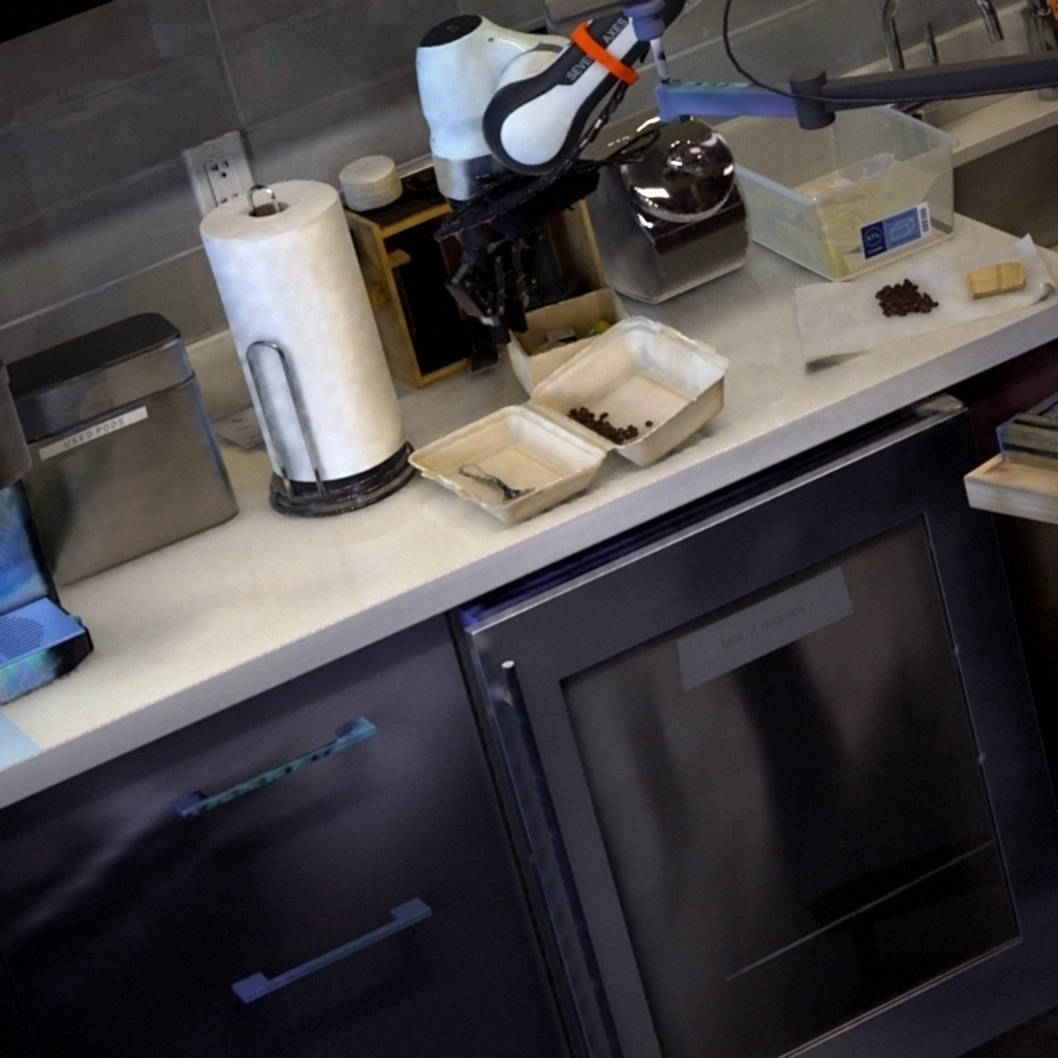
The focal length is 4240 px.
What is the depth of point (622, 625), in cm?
434.0
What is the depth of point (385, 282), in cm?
469.2
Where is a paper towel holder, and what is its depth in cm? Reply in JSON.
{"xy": [329, 488], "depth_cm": 448.3}
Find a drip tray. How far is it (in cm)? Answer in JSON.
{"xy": [56, 659], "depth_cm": 426.7}
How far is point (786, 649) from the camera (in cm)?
444.9
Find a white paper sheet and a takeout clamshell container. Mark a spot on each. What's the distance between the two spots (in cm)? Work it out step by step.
White paper sheet: pixel (818, 305), depth ≈ 465.3 cm
Takeout clamshell container: pixel (653, 386), depth ≈ 452.0 cm
Offset across the image ≈ 20.8 cm
Depth offset = 465.3 − 452.0 = 13.3 cm
Total distance = √(offset across the image² + depth offset²) = √(20.8² + 13.3²) = 24.7 cm
